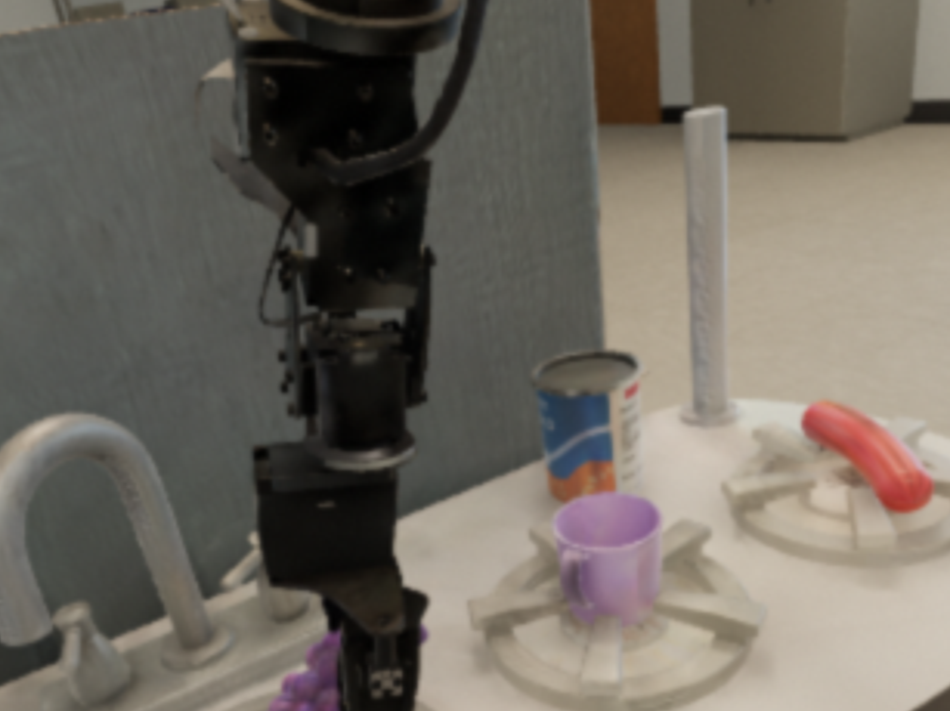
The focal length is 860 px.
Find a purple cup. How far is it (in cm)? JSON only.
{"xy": [629, 536], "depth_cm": 43.0}
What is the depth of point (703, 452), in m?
0.571
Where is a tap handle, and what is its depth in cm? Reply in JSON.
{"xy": [100, 663], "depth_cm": 41.3}
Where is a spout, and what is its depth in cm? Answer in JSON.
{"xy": [7, 570], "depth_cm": 33.4}
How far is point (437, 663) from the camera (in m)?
0.429
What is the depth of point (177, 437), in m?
0.527
